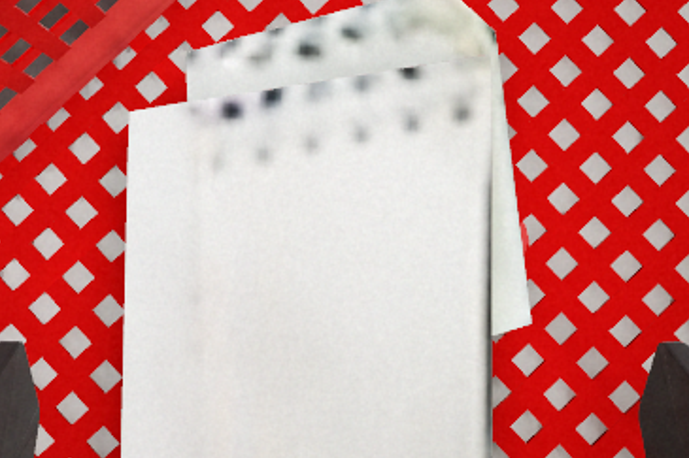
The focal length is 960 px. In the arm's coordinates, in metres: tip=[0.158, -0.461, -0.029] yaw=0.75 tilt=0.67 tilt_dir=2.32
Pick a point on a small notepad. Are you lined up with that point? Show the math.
Small notepad: pixel (270, 268)
Going straight down, the gripper lands at: (333, 331)
Offset right in the picture ≈ -0.011 m
Offset up in the picture ≈ 0.010 m
Picture right, in the arm's axes = (cos(yaw), sin(yaw)) = (cos(0.75), sin(0.75)) = (0.732, 0.682)
Picture up, in the arm's axes = (-sin(yaw), cos(yaw)) = (-0.682, 0.732)
Move = offset right × picture right + offset up × picture up = -0.011 × (0.732, 0.682) + 0.010 × (-0.682, 0.732) = (-0.015, 0.000) m
Target = tip + move = (0.158, -0.461) + (-0.015, 0.000) = (0.143, -0.461) m
Distance to move = √((-0.015)² + 0.000²) = 0.015 m
Lined up (within 0.02 m)? 0.015 < 0.02, so yes
